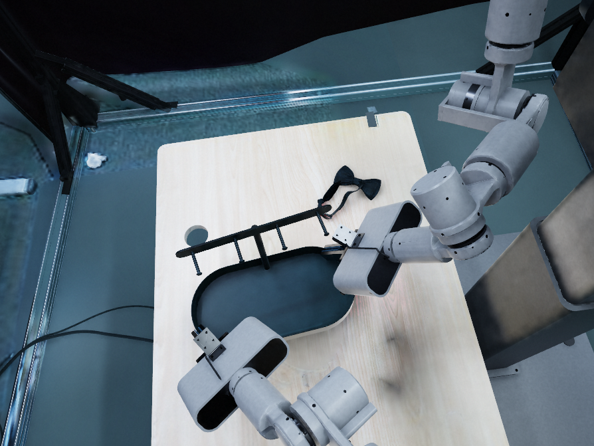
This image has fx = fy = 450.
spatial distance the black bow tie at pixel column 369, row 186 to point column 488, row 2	1.67 m.
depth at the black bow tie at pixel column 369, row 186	0.95 m.
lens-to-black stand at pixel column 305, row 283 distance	0.83 m.
